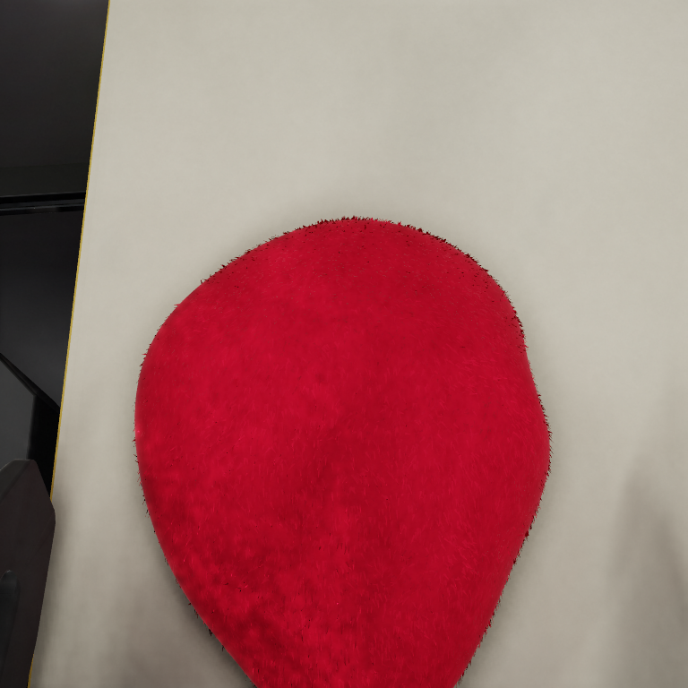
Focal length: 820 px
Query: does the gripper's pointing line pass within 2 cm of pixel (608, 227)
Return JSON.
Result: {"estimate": false}
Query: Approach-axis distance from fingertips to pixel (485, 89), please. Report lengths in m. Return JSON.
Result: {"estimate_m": 0.089}
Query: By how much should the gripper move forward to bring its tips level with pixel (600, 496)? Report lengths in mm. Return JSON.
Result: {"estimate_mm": 13}
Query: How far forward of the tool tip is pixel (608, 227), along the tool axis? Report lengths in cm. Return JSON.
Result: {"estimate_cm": 6.0}
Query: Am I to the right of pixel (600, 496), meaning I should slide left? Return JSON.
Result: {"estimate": false}
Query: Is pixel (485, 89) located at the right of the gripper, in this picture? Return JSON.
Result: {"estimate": true}
